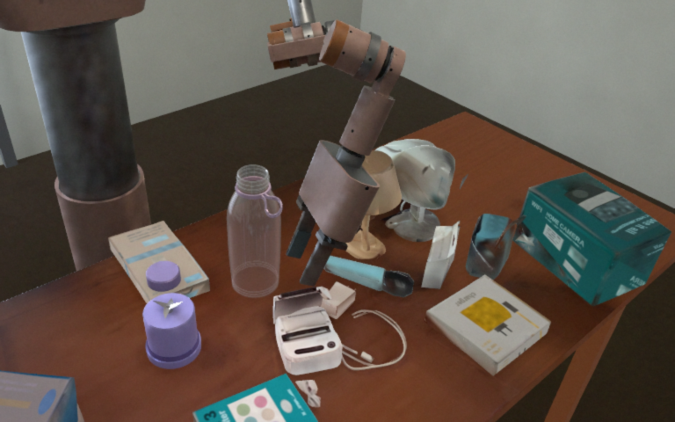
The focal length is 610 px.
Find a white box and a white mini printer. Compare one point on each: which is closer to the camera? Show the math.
White box: pixel (501, 315), depth ≈ 92.3 cm
White mini printer: pixel (307, 348), depth ≈ 83.8 cm
Depths: 83.8 < 92.3
Answer: white mini printer
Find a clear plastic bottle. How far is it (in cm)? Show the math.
Position in the image: (251, 238)
Opposite edges: (226, 230), (281, 232)
Size in the image = sqrt((281 - 226)^2 + (232 - 230)^2) = 55 px
True size ≈ 7.9 cm
Depth = focal length * true size / size in the image = 610 * 7.9 / 55 = 87.6 cm
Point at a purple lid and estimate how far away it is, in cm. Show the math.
Position in the image: (168, 272)
Opposite edges: (145, 276), (180, 276)
Size in the image = 180 - 145 = 35 px
True size ≈ 5.1 cm
Depth = focal length * true size / size in the image = 610 * 5.1 / 35 = 88.9 cm
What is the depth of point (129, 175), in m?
1.249
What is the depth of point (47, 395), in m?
0.622
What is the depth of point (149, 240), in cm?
101.5
